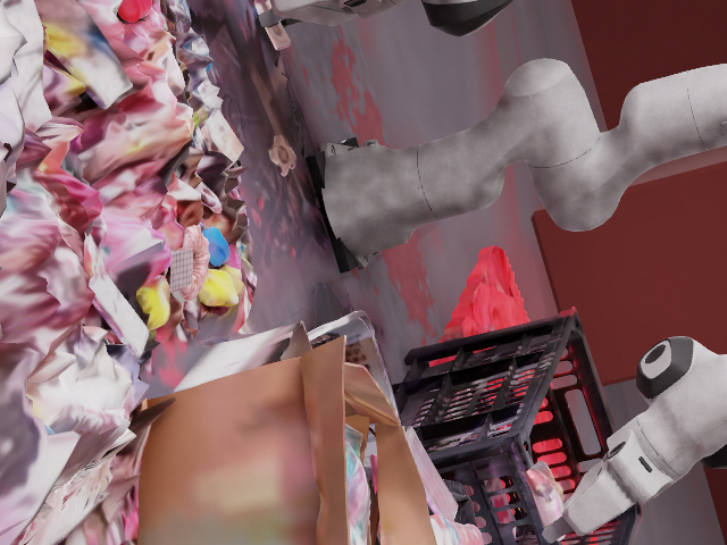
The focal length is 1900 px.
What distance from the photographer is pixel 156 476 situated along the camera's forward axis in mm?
1931

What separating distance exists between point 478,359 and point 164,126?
91.6 centimetres

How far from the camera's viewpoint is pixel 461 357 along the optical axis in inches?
109.98

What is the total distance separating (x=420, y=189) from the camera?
2619 millimetres

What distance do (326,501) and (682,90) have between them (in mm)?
932

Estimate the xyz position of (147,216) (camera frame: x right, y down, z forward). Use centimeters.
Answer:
(-23.4, -6.1, 204.8)

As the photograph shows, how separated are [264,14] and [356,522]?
71.7 cm

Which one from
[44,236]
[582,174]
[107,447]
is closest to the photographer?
[44,236]

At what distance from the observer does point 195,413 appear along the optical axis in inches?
76.63

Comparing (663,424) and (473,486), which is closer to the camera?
(663,424)

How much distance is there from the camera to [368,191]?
2639 millimetres

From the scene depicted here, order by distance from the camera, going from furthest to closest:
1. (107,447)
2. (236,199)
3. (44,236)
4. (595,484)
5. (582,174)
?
(582,174), (236,199), (595,484), (107,447), (44,236)

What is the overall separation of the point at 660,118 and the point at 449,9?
341 millimetres

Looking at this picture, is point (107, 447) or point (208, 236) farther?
point (208, 236)

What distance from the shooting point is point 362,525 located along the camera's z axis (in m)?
1.950

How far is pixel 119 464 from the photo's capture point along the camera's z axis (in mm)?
1904

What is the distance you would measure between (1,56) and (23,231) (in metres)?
0.149

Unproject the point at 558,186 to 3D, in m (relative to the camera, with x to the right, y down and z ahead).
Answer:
(0.265, -0.117, 2.580)

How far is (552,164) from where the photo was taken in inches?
100.88

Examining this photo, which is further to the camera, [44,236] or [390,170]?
[390,170]

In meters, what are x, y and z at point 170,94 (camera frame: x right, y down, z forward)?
(-0.207, -0.191, 2.033)

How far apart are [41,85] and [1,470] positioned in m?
0.465

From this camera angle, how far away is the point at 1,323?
1552mm
